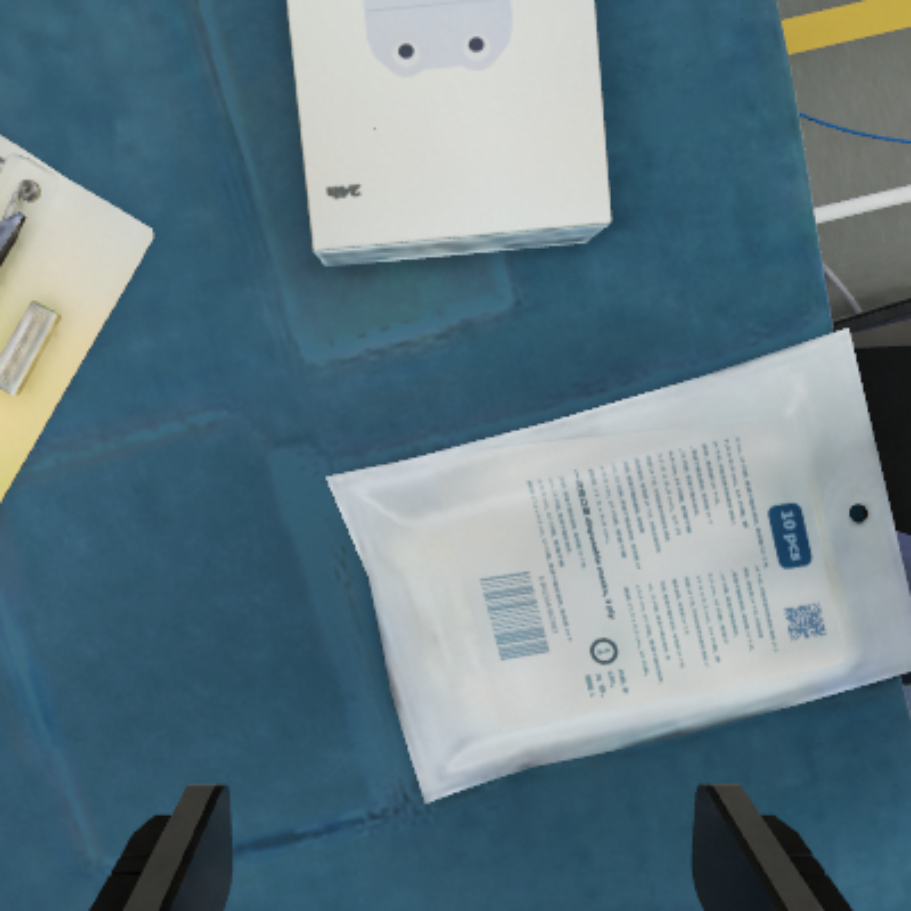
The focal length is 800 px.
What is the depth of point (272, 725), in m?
0.390
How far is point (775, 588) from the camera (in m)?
0.379
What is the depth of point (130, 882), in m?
0.124
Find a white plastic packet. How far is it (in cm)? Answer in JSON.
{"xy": [520, 579], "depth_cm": 37.6}
